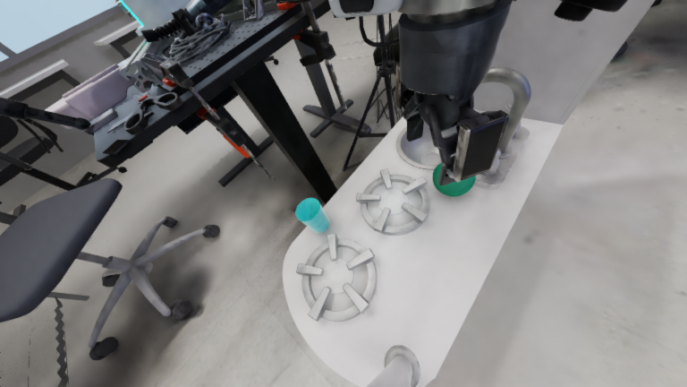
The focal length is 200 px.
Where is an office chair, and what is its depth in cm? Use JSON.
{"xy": [63, 233], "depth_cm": 63.2}
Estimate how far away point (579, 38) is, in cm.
29.4
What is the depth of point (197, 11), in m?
0.416
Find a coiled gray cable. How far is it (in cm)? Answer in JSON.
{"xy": [178, 47], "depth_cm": 39.7}
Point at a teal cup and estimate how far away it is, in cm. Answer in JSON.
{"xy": [310, 211], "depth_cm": 40.1}
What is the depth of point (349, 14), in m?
0.155
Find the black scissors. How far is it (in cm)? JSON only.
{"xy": [142, 118], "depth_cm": 29.2}
